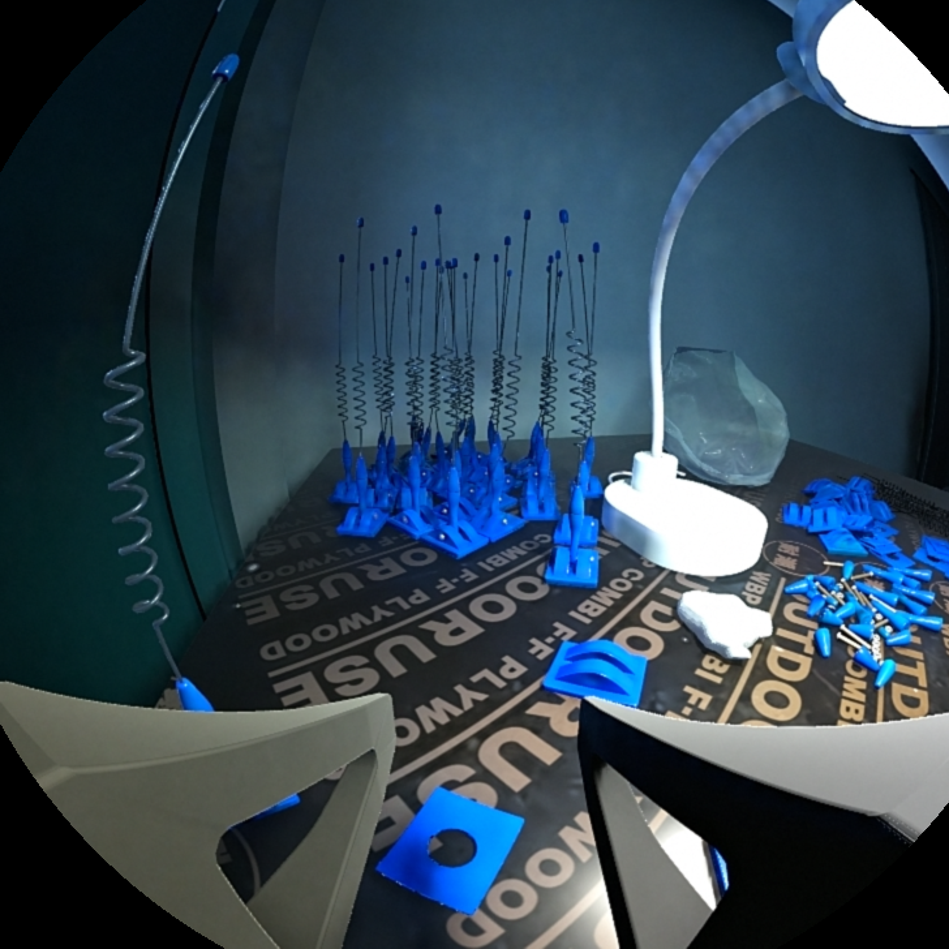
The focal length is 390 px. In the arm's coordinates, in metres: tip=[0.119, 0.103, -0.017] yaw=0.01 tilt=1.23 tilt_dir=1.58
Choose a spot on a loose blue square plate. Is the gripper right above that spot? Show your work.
Loose blue square plate: at (486, 833)
Where the gripper would land: (489, 825)
Gap right in the image ~ -0.001 m
Gap up in the image ~ -0.003 m
Image right, in the arm's axes = (cos(yaw), sin(yaw)) = (cos(0.01), sin(0.01)) = (1.000, 0.010)
Image up, in the arm's axes = (-sin(yaw), cos(yaw)) = (-0.010, 1.000)
Move = gap right * image right + gap up * image up = -0.001 * (1.000, 0.010) + (-0.003) * (-0.010, 1.000) = (-0.001, -0.003) m
Target = tip + move = (0.119, 0.103) + (-0.001, -0.003) = (0.118, 0.100) m
Length of the move = sqrt((-0.001)**2 + (-0.003)**2) = 0.003 m
Lined up (within 0.02 m)? 0.003 < 0.02, so yes
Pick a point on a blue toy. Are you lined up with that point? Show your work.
Blue toy: at (574, 559)
Where the gripper would land: (489, 825)
Gap right in the image ~ 0.054 m
Gap up in the image ~ 0.174 m
Image right, in the arm's axes = (cos(yaw), sin(yaw)) = (cos(0.01), sin(0.01)) = (1.000, 0.010)
Image up, in the arm's axes = (-sin(yaw), cos(yaw)) = (-0.010, 1.000)
Move = gap right * image right + gap up * image up = 0.054 * (1.000, 0.010) + 0.174 * (-0.010, 1.000) = (0.052, 0.175) m
Target = tip + move = (0.119, 0.103) + (0.052, 0.175) = (0.171, 0.278) m
Length of the move = sqrt(0.052**2 + 0.175**2) = 0.183 m
Lined up (within 0.02 m)? 0.183 >= 0.02, so no
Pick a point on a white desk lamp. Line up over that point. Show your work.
White desk lamp: at (709, 541)
Where the gripper would land: (489, 825)
Gap right in the image ~ 0.147 m
Gap up in the image ~ 0.159 m
Image right, in the arm's axes = (cos(yaw), sin(yaw)) = (cos(0.01), sin(0.01)) = (1.000, 0.010)
Image up, in the arm's axes = (-sin(yaw), cos(yaw)) = (-0.010, 1.000)
Move = gap right * image right + gap up * image up = 0.147 * (1.000, 0.010) + 0.159 * (-0.010, 1.000) = (0.145, 0.160) m
Target = tip + move = (0.119, 0.103) + (0.145, 0.160) = (0.264, 0.263) m
Length of the move = sqrt(0.145**2 + 0.160**2) = 0.216 m
Already lined up (within 0.02 m)? 0.216 >= 0.02, so no
